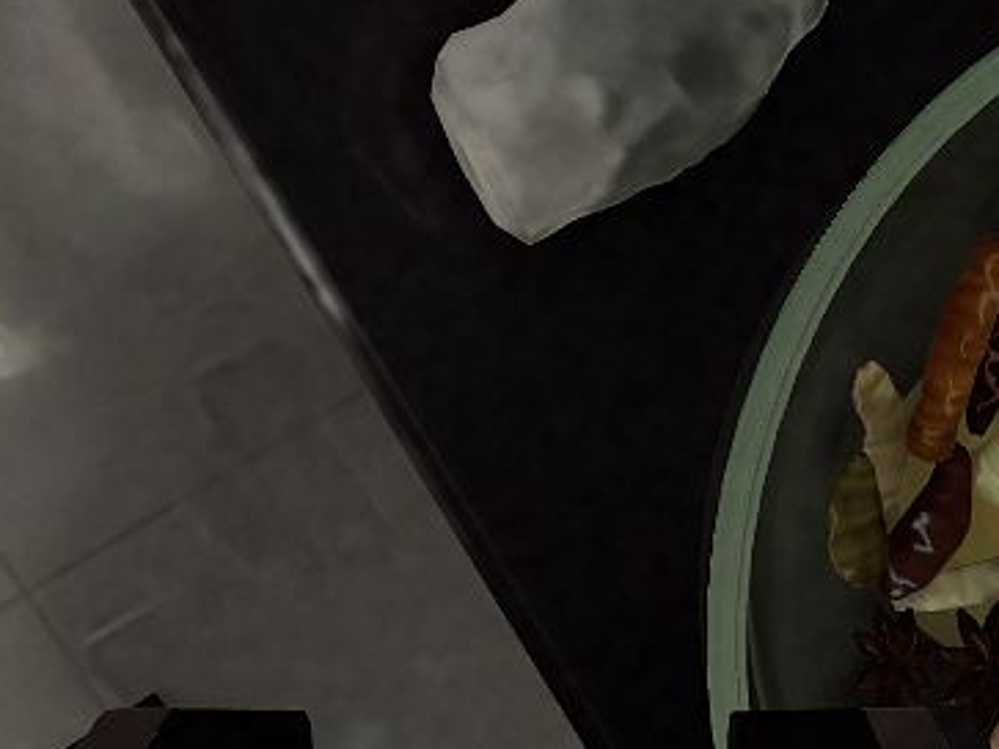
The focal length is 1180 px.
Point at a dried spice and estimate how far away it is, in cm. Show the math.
Location: (857, 486)
Opposite edges: (857, 451), (857, 586)
Size in the image = 586 - 451 = 135 px
Actual size ≈ 3.0 cm
Distance from the camera = focal length * actual size / size in the image = 1180 * 3.0 / 135 = 26.2 cm
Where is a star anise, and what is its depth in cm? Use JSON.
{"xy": [981, 681], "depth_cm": 25.6}
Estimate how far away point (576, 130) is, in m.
0.22
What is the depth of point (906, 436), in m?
0.26
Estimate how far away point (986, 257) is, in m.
0.24
